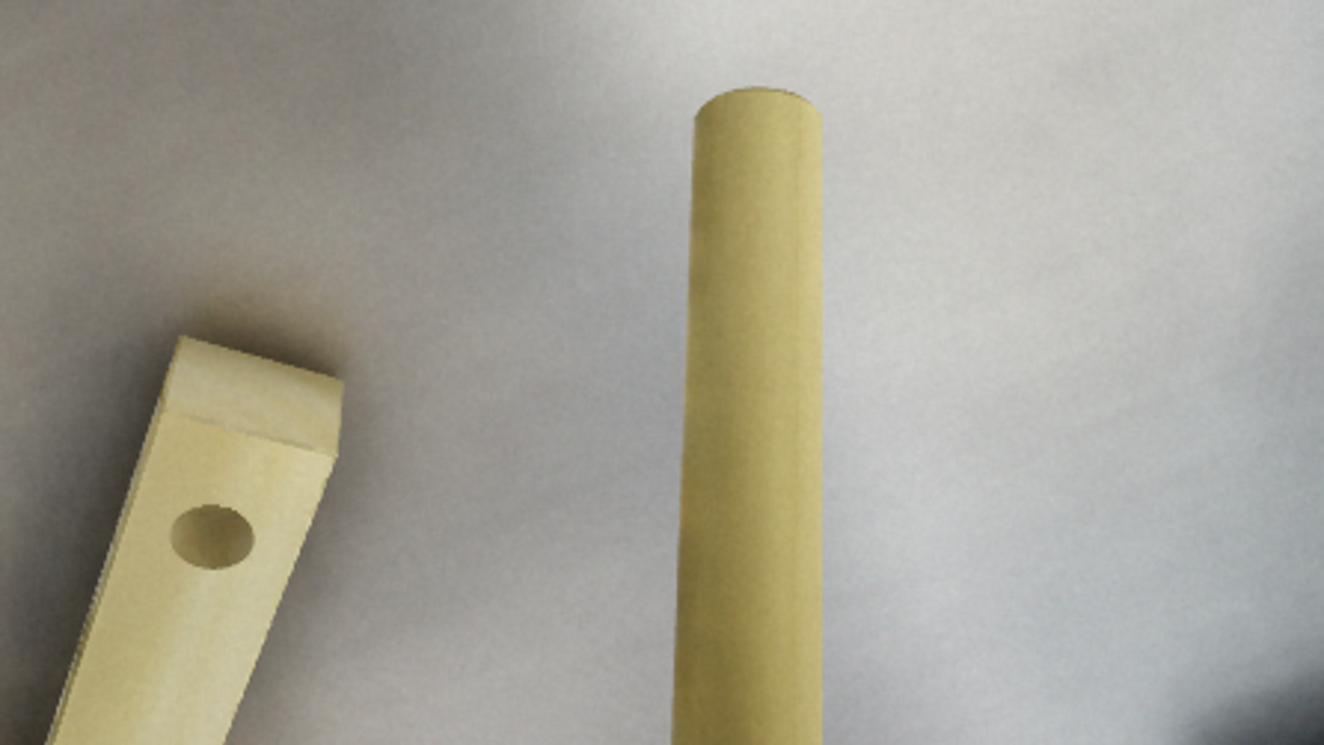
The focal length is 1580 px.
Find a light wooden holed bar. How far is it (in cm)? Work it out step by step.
Position in the image: (173, 615)
Endpoints: (65, 682), (225, 735)
Apparent size = sqrt((225 - 65)^2 + (735 - 682)^2) = 169 px
True size: about 1.8 cm
Depth = focal length * true size / apparent size = 1580 * 1.8 / 169 = 16.8 cm
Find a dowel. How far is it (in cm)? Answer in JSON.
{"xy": [749, 737], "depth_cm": 9.1}
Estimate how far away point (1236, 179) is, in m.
0.168
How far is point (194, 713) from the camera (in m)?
0.169
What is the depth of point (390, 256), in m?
0.160
